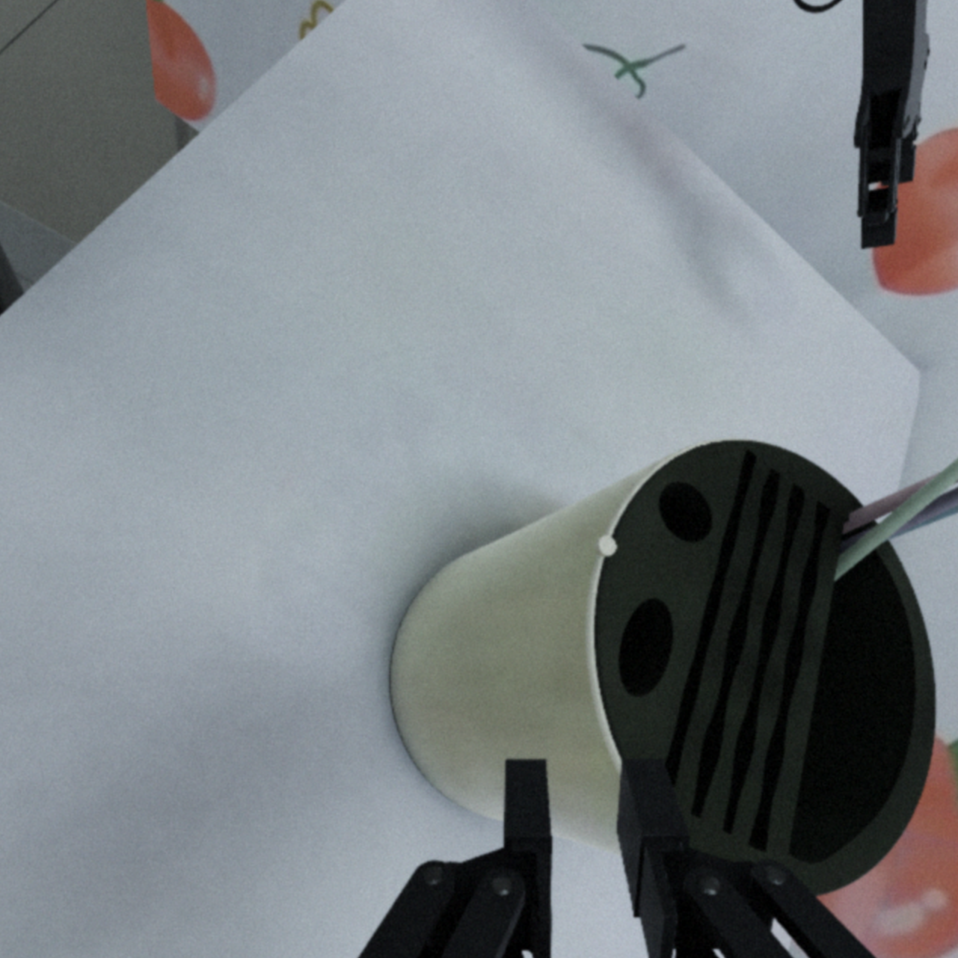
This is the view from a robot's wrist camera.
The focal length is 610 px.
Aligning the TCP with the pale green chopstick seen at [954, 475] requires a shift to the right.
Relative to the end effector, the spot at [273, 110] falls on the left.
To grasp the spot at [257, 144], the jaws have to slide left.
For pointing at the pale green chopstick seen at [954, 475], the required shift in the wrist image is up.
The spot at [257, 144] lies ahead of the gripper tips, along the gripper axis, by 0.338 m.
Measured along the approach axis, the fingertips are short of the pale green chopstick seen at [954, 475] by 0.078 m.
